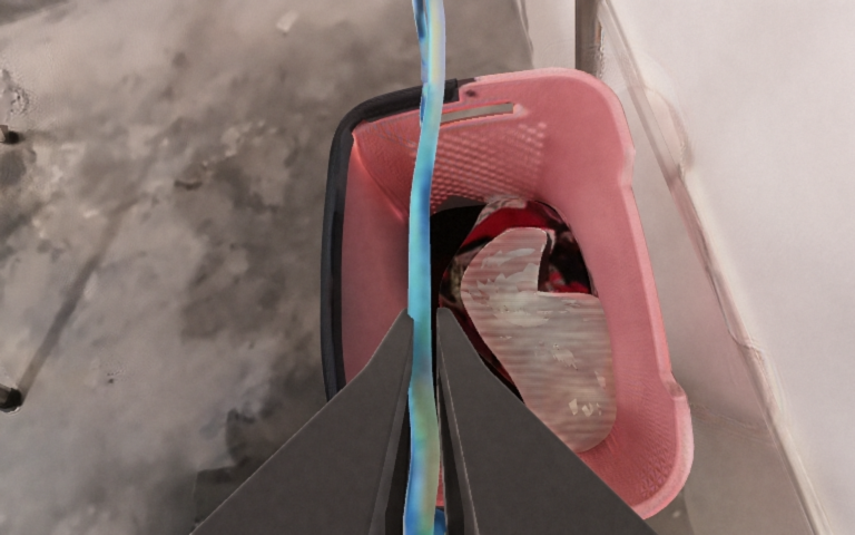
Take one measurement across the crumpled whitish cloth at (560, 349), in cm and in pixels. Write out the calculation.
Real span ≈ 27.2 cm
Endpoints: (489, 241), (612, 428)
Span in the image = √((612 − 489)² + (428 − 241)²) = 224 px
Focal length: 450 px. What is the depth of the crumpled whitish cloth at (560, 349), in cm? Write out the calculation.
Depth = focal length × real span ÷ span in the image = 450 × 27.2 ÷ 224 = 54.6 cm
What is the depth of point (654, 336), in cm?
39.6
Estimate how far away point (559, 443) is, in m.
0.06
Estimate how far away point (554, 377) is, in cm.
53.9
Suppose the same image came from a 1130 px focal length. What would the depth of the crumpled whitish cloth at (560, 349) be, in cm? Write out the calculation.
Depth = focal length × real span ÷ span in the image = 1130 × 27.2 ÷ 224 = 137.2 cm
